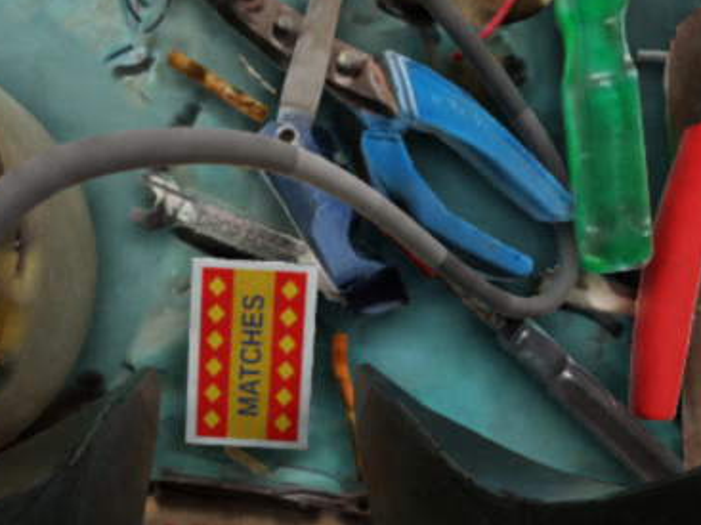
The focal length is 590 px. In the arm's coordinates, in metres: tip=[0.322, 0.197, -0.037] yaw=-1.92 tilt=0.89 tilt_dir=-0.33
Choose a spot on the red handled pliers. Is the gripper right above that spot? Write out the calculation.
Red handled pliers: at (675, 262)
Going straight down, the gripper lands at: (256, 357)
Gap right in the picture ≈ 0.109 m
Gap up in the picture ≈ 0.024 m
Picture right, in the arm's axes = (cos(yaw), sin(yaw)) = (cos(-1.92), sin(-1.92)) = (-0.342, -0.940)
Picture up, in the arm's axes = (-sin(yaw), cos(yaw)) = (0.940, -0.342)
Move = gap right × picture right + gap up × picture up = 0.109 × (-0.342, -0.940) + 0.024 × (0.940, -0.342) = (-0.015, -0.111) m
New position = tip + move = (0.322, 0.197) + (-0.015, -0.111) = (0.307, 0.086) m
Length of the move = √((-0.015)² + (-0.111)²) = 0.112 m
Lined up (within 0.02 m)? 0.112 ≥ 0.02, so no
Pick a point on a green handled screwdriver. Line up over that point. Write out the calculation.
Green handled screwdriver: at (587, 84)
Going straight down, the gripper lands at: (256, 357)
Gap right in the picture ≈ 0.086 m
Gap up in the picture ≈ 0.070 m
Picture right, in the arm's axes = (cos(yaw), sin(yaw)) = (cos(-1.92), sin(-1.92)) = (-0.342, -0.940)
Picture up, in the arm's axes = (-sin(yaw), cos(yaw)) = (0.940, -0.342)
Move = gap right × picture right + gap up × picture up = 0.086 × (-0.342, -0.940) + 0.070 × (0.940, -0.342) = (0.036, -0.105) m
New position = tip + move = (0.322, 0.197) + (0.036, -0.105) = (0.358, 0.092) m
Length of the move = √(0.036² + (-0.105)²) = 0.111 m
Lined up before the move (within 0.02 m)? 0.111 ≥ 0.02, so no
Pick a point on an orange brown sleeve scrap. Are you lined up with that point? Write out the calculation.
Orange brown sleeve scrap: at (195, 73)
Going straight down, the gripper lands at: (256, 357)
Gap right in the picture ≈ -0.017 m
Gap up in the picture ≈ 0.078 m
Picture right, in the arm's axes = (cos(yaw), sin(yaw)) = (cos(-1.92), sin(-1.92)) = (-0.342, -0.940)
Picture up, in the arm's axes = (-sin(yaw), cos(yaw)) = (0.940, -0.342)
Move = gap right × picture right + gap up × picture up = -0.017 × (-0.342, -0.940) + 0.078 × (0.940, -0.342) = (0.079, -0.011) m
New position = tip + move = (0.322, 0.197) + (0.079, -0.011) = (0.401, 0.186) m
Length of the move = √(0.079² + (-0.011)²) = 0.080 m
Lined up (within 0.02 m)? 0.080 ≥ 0.02, so no
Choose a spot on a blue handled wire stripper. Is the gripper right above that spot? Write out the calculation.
Blue handled wire stripper: at (381, 79)
Going straight down, the gripper lands at: (256, 357)
Gap right in the picture ≈ 0.034 m
Gap up in the picture ≈ 0.074 m
Picture right, in the arm's axes = (cos(yaw), sin(yaw)) = (cos(-1.92), sin(-1.92)) = (-0.342, -0.940)
Picture up, in the arm's axes = (-sin(yaw), cos(yaw)) = (0.940, -0.342)
Move = gap right × picture right + gap up × picture up = 0.034 × (-0.342, -0.940) + 0.074 × (0.940, -0.342) = (0.058, -0.057) m
New position = tip + move = (0.322, 0.197) + (0.058, -0.057) = (0.380, 0.140) m
Length of the move = √(0.058² + (-0.057)²) = 0.081 m
Lined up (within 0.02 m)? 0.081 ≥ 0.02, so no
